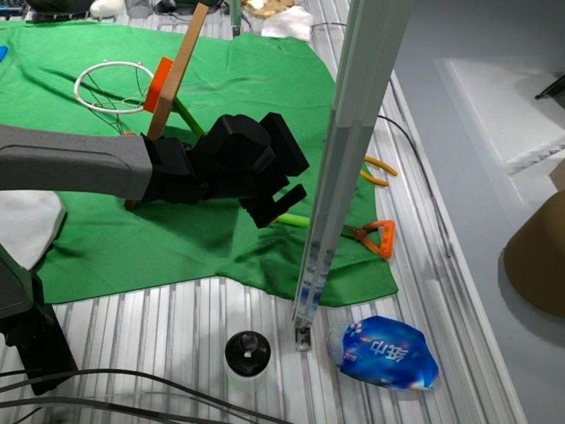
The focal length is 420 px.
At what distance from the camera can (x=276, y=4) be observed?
1.240m

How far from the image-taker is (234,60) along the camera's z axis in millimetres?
1116

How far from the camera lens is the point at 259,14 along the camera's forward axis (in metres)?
1.249

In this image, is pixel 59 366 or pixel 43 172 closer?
pixel 43 172

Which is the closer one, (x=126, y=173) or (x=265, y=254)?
(x=126, y=173)

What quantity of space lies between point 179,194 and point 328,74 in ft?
2.426

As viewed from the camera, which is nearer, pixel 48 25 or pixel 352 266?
pixel 352 266

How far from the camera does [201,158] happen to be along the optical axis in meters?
0.527

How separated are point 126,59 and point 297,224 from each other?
2.272 feet

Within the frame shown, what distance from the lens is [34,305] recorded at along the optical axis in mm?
581

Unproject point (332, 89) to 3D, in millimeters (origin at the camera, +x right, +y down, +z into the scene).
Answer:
(129, -315, 1077)

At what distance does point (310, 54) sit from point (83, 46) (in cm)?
62.9

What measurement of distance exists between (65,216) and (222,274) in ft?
1.145

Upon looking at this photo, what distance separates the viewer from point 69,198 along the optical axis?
85.1 centimetres

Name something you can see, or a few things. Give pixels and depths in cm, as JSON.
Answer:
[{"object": "basketball hoop", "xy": [166, 72], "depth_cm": 68.8}, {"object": "blue plastic package", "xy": [397, 362], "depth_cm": 65.4}, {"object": "dark cable", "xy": [152, 413], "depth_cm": 60.1}]

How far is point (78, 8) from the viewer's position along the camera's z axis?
47.91 inches

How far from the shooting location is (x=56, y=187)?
0.439m

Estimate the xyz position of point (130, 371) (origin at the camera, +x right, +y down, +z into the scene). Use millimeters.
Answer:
(-230, 242, 627)
